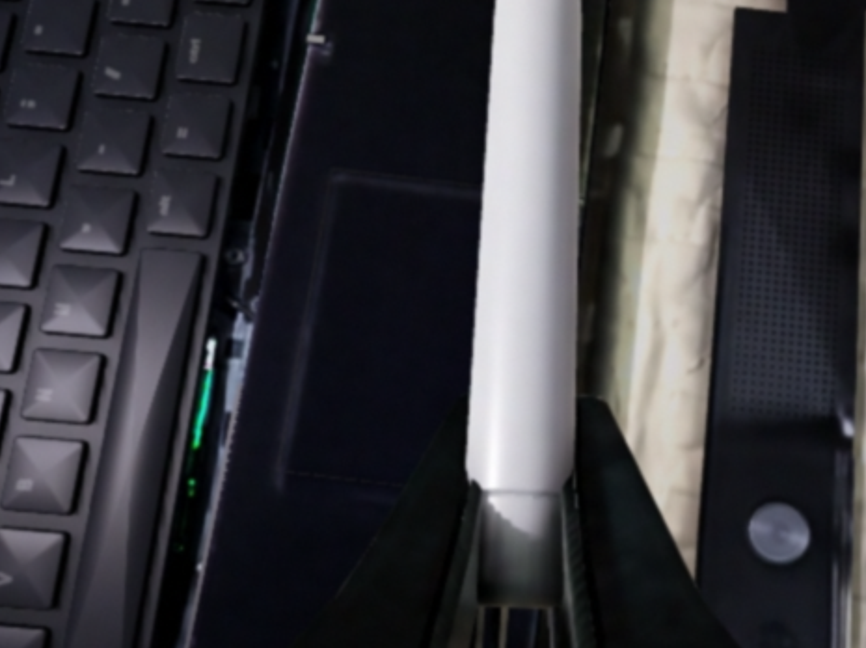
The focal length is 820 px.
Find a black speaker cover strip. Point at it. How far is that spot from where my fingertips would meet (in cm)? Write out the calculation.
Where the fingertips would meet: at (523, 441), depth ≈ 9.5 cm
Black speaker cover strip: at (798, 589), depth ≈ 20.0 cm
Ahead = object depth − fingertip depth = 20.0 − 9.5 = 10.5 cm
Right of the fingertips ≈ 6.4 cm
Down from the fingertips ≈ 5.3 cm
Straight-line distance = √(ahead² + right² + down²) = √(10.5² + 6.4² + 5.3²) = 13.4 cm
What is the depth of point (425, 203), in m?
0.20
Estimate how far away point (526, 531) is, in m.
0.07
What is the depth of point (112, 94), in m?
0.21
